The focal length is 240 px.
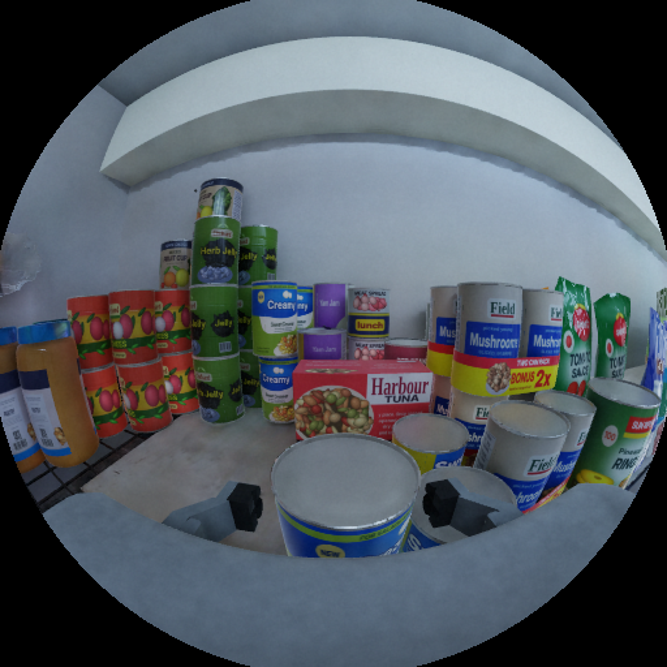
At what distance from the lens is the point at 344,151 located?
17.07 inches

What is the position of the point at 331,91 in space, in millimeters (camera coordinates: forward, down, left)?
(285, -465, 4)

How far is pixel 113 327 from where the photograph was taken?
0.806 ft

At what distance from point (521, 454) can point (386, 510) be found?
111 millimetres

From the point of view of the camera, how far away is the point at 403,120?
14.14 inches

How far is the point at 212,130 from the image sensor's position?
0.357m

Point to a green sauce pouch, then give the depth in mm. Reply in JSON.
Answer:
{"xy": [601, 322], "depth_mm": 203}

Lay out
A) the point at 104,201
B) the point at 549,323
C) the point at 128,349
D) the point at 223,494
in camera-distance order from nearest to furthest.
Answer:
the point at 223,494, the point at 549,323, the point at 128,349, the point at 104,201

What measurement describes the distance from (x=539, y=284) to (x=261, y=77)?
2.721 ft

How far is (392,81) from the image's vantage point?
0.874 ft

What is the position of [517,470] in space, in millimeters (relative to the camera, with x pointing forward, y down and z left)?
(110, 96, -129)

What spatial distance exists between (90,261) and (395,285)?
2.683 ft

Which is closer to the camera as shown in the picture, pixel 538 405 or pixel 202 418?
pixel 538 405

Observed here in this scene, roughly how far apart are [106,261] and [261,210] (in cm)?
51.9

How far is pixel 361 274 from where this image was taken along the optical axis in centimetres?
46.8

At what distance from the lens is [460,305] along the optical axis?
21.5 centimetres

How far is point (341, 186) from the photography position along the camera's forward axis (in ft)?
1.464

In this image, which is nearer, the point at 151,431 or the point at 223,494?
the point at 223,494
